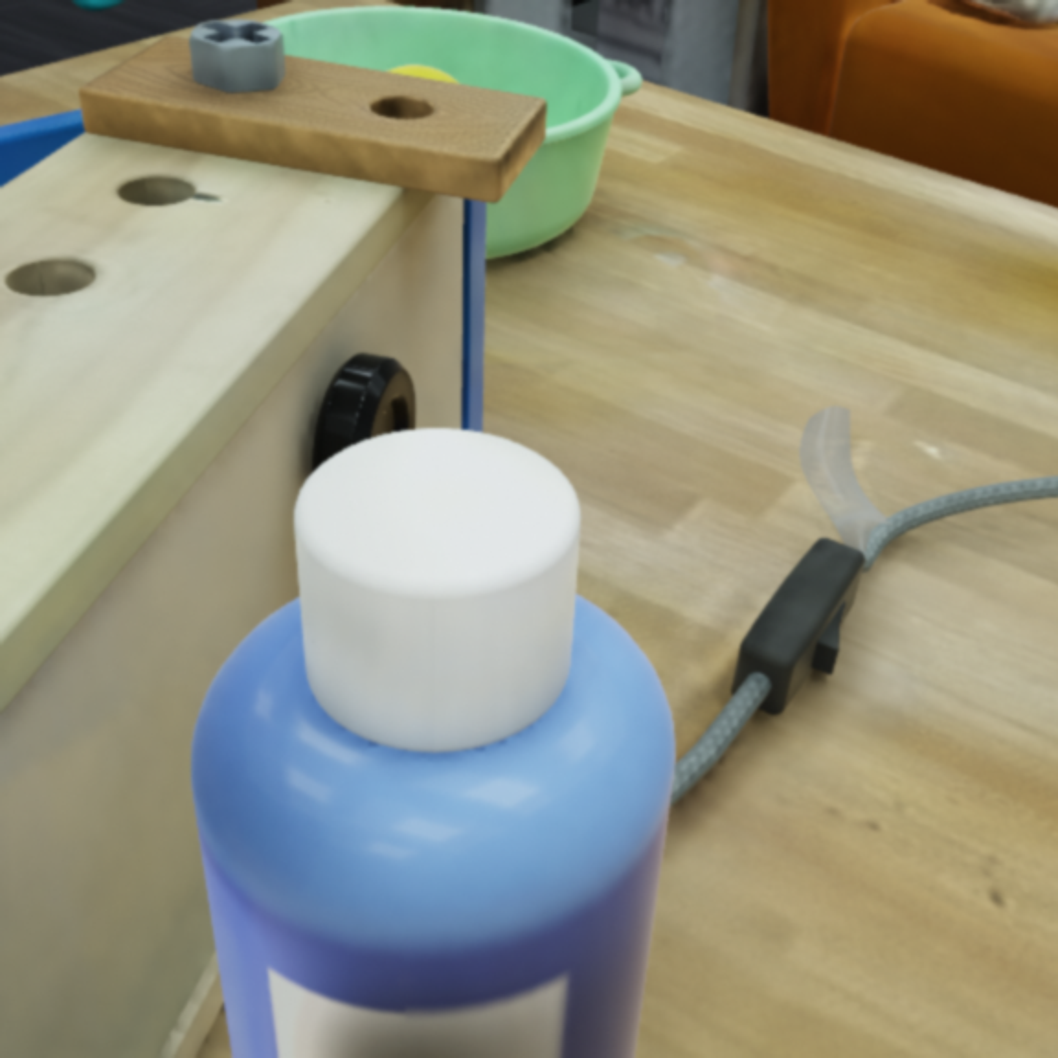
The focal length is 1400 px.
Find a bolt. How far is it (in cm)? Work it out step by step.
Position in the image: (217, 67)
Edges: (191, 56), (284, 56)
Apparent size = 284 - 191 = 93 px
True size ≈ 1.9 cm
Depth = focal length * true size / apparent size = 1400 * 1.9 / 93 = 28.6 cm
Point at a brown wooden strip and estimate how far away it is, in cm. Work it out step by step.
Position in the image: (327, 138)
Edges: (92, 78), (534, 153)
Apparent size = sqrt((534 - 92)^2 + (153 - 78)^2) = 448 px
True size ≈ 9.3 cm
Depth = focal length * true size / apparent size = 1400 * 9.3 / 448 = 29.1 cm
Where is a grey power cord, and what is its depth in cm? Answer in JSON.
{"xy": [788, 630], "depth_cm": 34.5}
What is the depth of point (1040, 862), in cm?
31.9
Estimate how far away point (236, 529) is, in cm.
23.7
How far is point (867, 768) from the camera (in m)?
0.338
